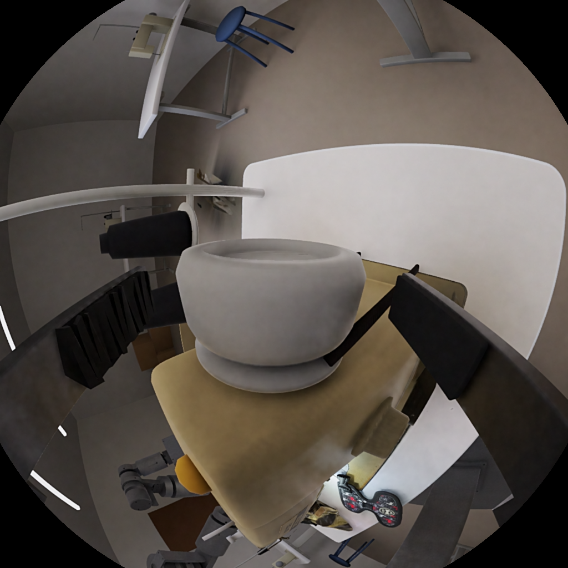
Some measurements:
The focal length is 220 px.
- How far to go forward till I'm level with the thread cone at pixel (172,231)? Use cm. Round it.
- The axial distance from the jaws to the thread cone at pixel (172,231) is 18 centimetres.
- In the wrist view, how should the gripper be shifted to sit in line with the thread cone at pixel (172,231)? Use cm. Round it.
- The planar move that aligns the end effector with the thread cone at pixel (172,231) is 13 centimetres to the left and 0 centimetres up.
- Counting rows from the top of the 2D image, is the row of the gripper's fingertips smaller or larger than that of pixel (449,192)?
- The row number is larger for the gripper's fingertips.
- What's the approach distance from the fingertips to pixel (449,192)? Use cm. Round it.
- Measured along the approach axis, the fingertips are short of pixel (449,192) by 11 centimetres.
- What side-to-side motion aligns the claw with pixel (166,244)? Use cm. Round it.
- The horizontal offset in the image from the tool tip to pixel (166,244) is 14 centimetres to the left.
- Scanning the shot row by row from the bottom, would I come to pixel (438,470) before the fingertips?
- Yes.
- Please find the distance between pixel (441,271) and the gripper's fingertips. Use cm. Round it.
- The separation between the fingertips and pixel (441,271) measures 20 centimetres.
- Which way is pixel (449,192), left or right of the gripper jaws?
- The lateral correction needed for pixel (449,192) is to the right.
